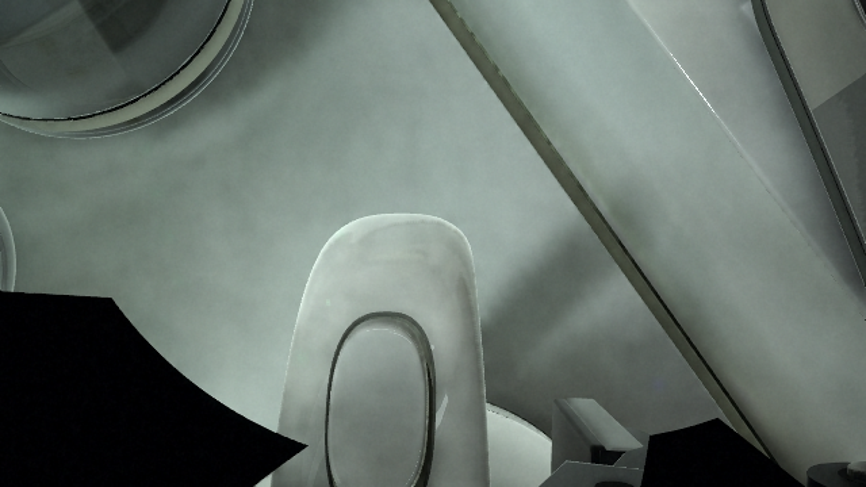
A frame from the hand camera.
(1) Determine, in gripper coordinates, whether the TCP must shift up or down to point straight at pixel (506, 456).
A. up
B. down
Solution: B
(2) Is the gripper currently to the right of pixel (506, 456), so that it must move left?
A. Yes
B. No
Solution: B
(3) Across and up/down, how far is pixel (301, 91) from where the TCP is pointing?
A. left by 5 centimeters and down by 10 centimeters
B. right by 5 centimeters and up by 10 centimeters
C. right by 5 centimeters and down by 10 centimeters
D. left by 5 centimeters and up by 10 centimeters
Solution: D
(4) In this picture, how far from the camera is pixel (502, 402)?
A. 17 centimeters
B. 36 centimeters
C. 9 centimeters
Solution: B
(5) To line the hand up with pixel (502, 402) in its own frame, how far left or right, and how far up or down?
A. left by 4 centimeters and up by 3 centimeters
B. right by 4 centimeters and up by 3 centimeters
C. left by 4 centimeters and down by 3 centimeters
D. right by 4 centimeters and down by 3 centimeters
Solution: D
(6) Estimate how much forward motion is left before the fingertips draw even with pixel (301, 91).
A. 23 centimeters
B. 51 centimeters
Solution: A
